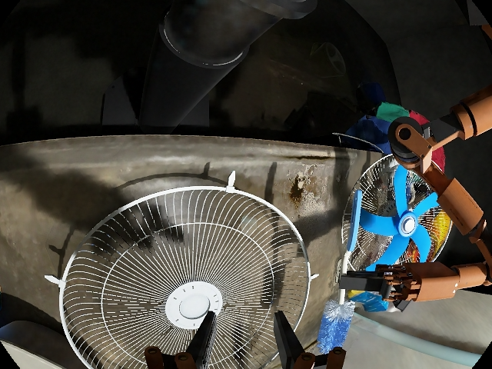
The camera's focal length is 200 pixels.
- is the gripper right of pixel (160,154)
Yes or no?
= yes
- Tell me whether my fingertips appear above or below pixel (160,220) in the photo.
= below
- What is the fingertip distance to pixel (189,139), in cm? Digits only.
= 25.1
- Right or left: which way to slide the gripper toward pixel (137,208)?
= left
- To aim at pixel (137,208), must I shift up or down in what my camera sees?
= up
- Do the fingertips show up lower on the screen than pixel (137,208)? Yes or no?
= yes
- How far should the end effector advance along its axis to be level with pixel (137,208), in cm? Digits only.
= 9.9
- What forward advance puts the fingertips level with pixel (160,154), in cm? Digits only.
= 9.3
